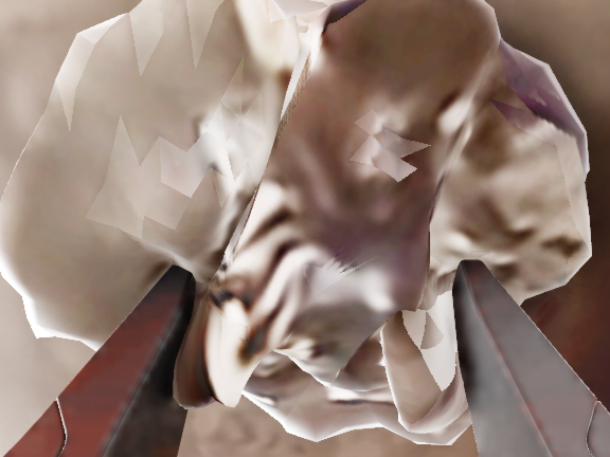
Please report the distance between the lens and the point at (587, 255). In cm, please. -> 9.9 centimeters
Please report the distance between the lens and the point at (211, 270). In cm, please. -> 9.7 centimeters
Please report the distance between the lens and the point at (298, 120). In cm, please. -> 8.5 centimeters
Please report the distance between the lens and the point at (281, 42). In cm, please. -> 8.8 centimeters
Please report the distance between the lens and the point at (177, 443). In cm, please. -> 9.6 centimeters
Please report the distance between the lens and the point at (287, 174). In cm, please. -> 8.9 centimeters
From the point at (347, 402), how far is the point at (177, 443)? In cm, please. -> 4.5 centimeters
From where this photo was taken, how far away is the point at (347, 402)? In cm, please. -> 12.7 centimeters
